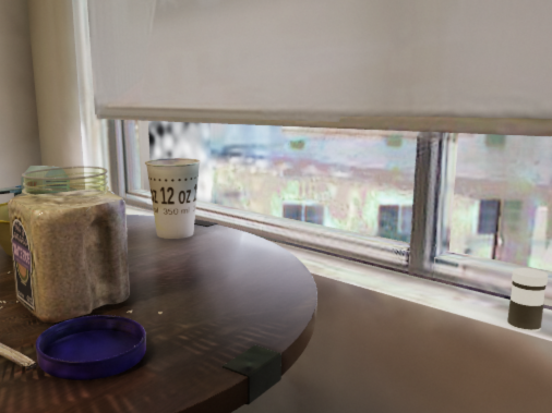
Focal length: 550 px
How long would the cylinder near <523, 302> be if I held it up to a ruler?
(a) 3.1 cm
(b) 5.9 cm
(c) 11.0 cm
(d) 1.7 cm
c
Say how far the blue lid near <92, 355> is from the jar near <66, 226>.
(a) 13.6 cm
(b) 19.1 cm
a
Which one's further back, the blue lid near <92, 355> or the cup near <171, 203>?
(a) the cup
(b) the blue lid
a
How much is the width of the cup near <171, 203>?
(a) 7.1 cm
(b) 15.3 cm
a
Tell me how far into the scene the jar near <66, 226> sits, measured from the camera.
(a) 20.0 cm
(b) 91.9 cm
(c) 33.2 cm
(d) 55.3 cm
d
